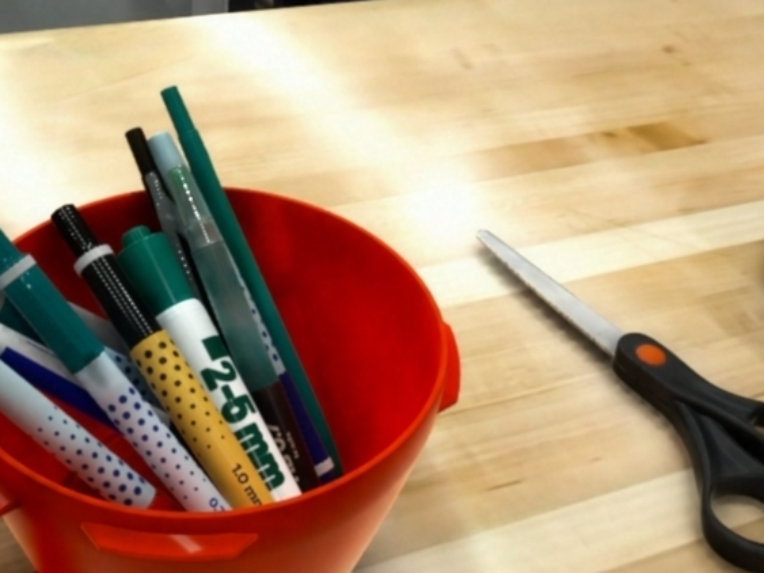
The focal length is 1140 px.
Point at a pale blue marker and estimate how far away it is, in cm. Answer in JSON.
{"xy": [87, 454], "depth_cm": 30.1}
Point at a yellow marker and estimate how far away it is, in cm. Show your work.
Pixel: (231, 484)
Endpoints: (183, 438), (219, 414)
Span in the image = sqrt((219 - 183)^2 + (438 - 414)^2) = 43 px
Physical span: about 1.2 cm
Distance from the camera = focal length * physical span / span in the image = 1140 * 1.2 / 43 = 31.8 cm
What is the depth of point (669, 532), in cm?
37.7
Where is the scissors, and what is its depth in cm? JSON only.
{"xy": [760, 469], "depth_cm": 39.1}
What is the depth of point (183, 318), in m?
0.343
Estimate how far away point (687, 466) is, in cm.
40.3
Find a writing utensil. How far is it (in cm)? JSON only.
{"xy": [246, 327], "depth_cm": 34.9}
